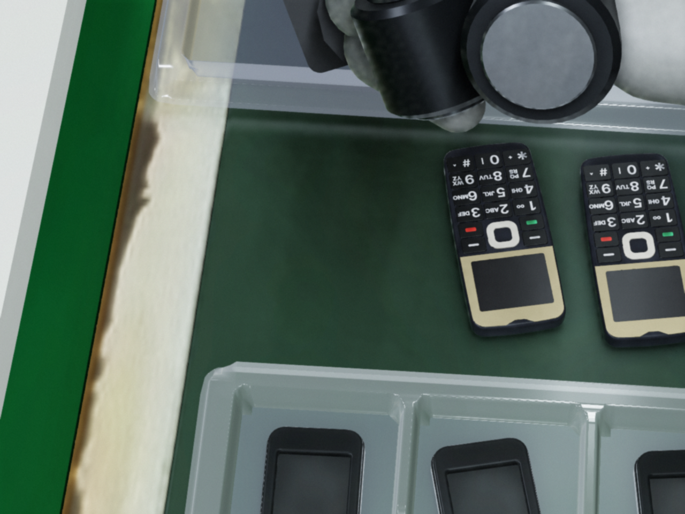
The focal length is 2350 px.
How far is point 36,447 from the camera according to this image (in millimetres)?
1145

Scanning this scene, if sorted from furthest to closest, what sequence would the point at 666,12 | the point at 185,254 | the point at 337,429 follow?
the point at 185,254
the point at 337,429
the point at 666,12

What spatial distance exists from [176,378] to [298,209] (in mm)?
116

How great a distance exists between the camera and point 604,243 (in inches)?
46.31

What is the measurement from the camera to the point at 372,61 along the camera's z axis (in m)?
0.982

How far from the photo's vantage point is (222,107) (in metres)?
1.247

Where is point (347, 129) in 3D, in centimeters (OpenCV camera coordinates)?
(0.2, -6.7, 123.7)

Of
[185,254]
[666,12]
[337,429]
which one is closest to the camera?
[666,12]

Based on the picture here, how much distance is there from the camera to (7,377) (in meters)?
0.579

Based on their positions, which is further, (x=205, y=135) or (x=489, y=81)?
(x=205, y=135)

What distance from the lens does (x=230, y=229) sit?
3.953 feet

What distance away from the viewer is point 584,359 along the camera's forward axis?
1.157m

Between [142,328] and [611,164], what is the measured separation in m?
0.253

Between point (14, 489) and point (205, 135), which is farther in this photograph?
point (205, 135)

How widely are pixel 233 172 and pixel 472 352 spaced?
164 mm

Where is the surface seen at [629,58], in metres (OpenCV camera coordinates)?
(0.112, -0.078, 0.923)

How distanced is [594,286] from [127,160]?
25.4 cm

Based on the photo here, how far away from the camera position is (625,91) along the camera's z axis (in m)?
0.942

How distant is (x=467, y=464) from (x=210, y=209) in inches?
8.00

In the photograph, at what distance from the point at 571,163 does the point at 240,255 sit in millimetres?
179

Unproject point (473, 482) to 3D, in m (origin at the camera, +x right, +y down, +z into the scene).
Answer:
(0.062, 0.106, 1.110)

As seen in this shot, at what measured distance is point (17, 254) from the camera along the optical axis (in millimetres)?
581

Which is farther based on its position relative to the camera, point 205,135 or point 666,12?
point 205,135
